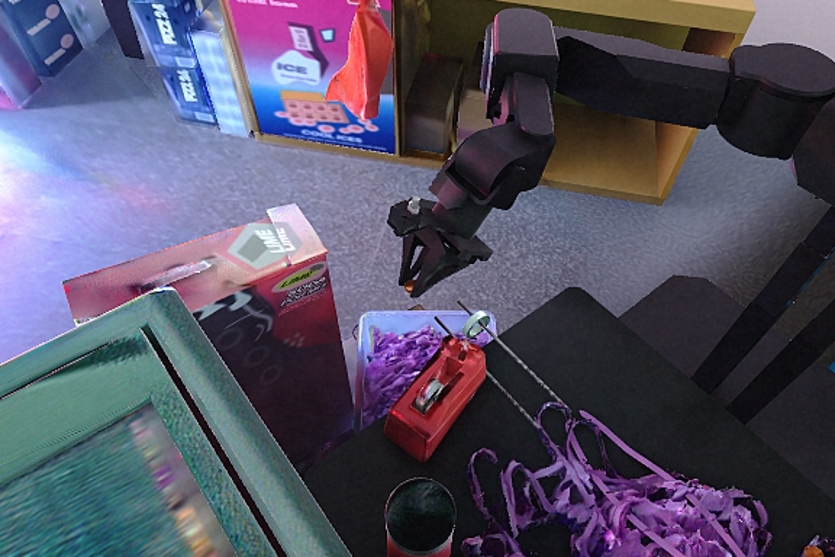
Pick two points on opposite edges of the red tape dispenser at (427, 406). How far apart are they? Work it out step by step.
True size: about 15.5 cm
Edge pixels: (399, 446), (473, 343)
Size in the image = sqrt((473 - 399)^2 + (446 - 343)^2) = 127 px
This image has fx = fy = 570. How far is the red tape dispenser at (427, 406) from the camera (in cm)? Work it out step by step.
Distance from the camera = focal length * true size / size in the image = 570 * 15.5 / 127 = 69.6 cm
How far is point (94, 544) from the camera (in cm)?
47.3
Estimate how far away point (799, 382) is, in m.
1.366
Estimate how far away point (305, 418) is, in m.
1.029
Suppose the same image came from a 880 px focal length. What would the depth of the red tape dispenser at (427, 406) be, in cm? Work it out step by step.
Distance from the camera = focal length * true size / size in the image = 880 * 15.5 / 127 = 107.4 cm
